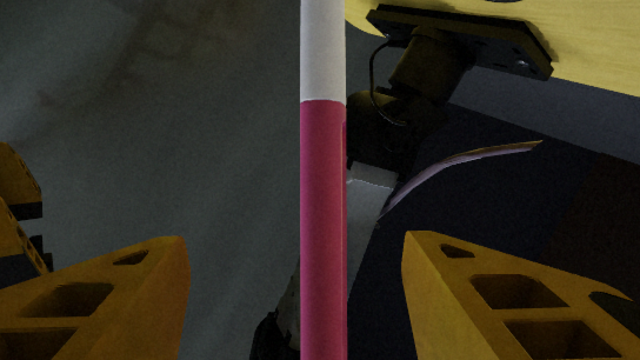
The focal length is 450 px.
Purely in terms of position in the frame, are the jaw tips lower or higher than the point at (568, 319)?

higher

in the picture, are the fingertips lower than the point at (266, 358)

no

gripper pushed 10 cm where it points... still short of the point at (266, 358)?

yes

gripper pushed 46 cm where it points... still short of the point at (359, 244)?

no

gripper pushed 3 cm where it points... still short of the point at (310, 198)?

no

